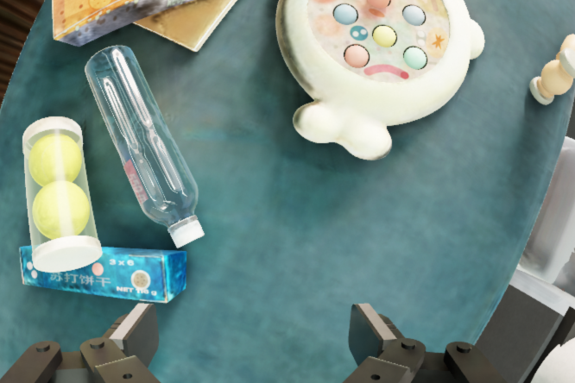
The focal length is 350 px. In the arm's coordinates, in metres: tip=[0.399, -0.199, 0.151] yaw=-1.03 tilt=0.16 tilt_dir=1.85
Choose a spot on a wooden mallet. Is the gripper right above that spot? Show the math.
Wooden mallet: at (543, 85)
Where the gripper would land: (286, 242)
Error right in the image ≈ 0.289 m
Error up in the image ≈ 0.181 m
Image right, in the arm's axes = (cos(yaw), sin(yaw)) = (cos(-1.03), sin(-1.03)) = (0.515, -0.857)
Image up, in the arm's axes = (-sin(yaw), cos(yaw)) = (0.857, 0.515)
Move = error right · image right + error up · image up = 0.289 · (0.515, -0.857) + 0.181 · (0.857, 0.515) = (0.304, -0.154) m
Goal = tip + move = (0.399, -0.199) + (0.304, -0.154) = (0.703, -0.353) m
Length of the move = √(0.304² + (-0.154)²) = 0.341 m
Lined up (within 0.02 m)? 0.341 ≥ 0.02, so no
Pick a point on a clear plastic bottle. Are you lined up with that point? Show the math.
Clear plastic bottle: at (116, 101)
Where the gripper would land: (286, 242)
Error right in the image ≈ -0.158 m
Error up in the image ≈ 0.144 m
Image right, in the arm's axes = (cos(yaw), sin(yaw)) = (cos(-1.03), sin(-1.03)) = (0.515, -0.857)
Image up, in the arm's axes = (-sin(yaw), cos(yaw)) = (0.857, 0.515)
Move = error right · image right + error up · image up = -0.158 · (0.515, -0.857) + 0.144 · (0.857, 0.515) = (0.042, 0.210) m
Goal = tip + move = (0.399, -0.199) + (0.042, 0.210) = (0.441, 0.011) m
Length of the move = √(0.042² + 0.210²) = 0.214 m
Lined up (within 0.02 m)? 0.214 ≥ 0.02, so no
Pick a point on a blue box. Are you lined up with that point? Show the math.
Blue box: at (145, 277)
Where the gripper would land: (286, 242)
Error right in the image ≈ -0.137 m
Error up in the image ≈ -0.032 m
Image right, in the arm's axes = (cos(yaw), sin(yaw)) = (cos(-1.03), sin(-1.03)) = (0.515, -0.857)
Image up, in the arm's axes = (-sin(yaw), cos(yaw)) = (0.857, 0.515)
Move = error right · image right + error up · image up = -0.137 · (0.515, -0.857) + (-0.032) · (0.857, 0.515) = (-0.098, 0.101) m
Goal = tip + move = (0.399, -0.199) + (-0.098, 0.101) = (0.301, -0.098) m
Length of the move = √((-0.098)² + 0.101²) = 0.141 m
Lined up (within 0.02 m)? 0.141 ≥ 0.02, so no
